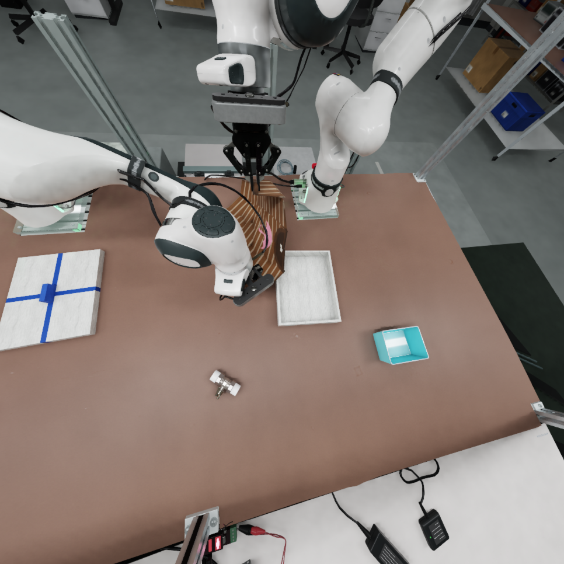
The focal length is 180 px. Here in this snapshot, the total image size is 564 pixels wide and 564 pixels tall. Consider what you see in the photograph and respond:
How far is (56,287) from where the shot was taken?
2.034 feet

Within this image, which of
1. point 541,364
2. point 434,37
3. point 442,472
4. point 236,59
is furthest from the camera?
point 541,364

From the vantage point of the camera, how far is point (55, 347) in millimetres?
586

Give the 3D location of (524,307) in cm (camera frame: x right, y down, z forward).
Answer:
(159.0, 16.8, 113.2)

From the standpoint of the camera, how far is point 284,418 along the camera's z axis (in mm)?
579

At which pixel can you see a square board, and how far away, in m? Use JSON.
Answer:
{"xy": [73, 285], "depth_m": 0.627}

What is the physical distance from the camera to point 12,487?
488 mm

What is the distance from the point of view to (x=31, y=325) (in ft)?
1.91

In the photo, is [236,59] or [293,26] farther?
[236,59]

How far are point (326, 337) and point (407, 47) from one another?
2.618ft

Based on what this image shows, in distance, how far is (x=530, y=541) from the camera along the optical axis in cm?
54.1

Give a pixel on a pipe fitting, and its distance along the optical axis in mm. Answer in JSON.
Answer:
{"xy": [222, 381], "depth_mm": 571}

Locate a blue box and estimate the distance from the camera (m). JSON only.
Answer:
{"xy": [395, 348], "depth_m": 0.675}

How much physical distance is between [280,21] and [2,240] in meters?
1.09

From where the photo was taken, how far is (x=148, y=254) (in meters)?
0.70

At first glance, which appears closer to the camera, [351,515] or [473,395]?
[351,515]

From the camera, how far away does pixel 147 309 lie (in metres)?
0.64

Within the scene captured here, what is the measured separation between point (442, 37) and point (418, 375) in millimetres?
947

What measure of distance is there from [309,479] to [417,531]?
1.128ft

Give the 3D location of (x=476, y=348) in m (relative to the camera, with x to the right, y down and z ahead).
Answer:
(0.784, 0.264, 0.706)
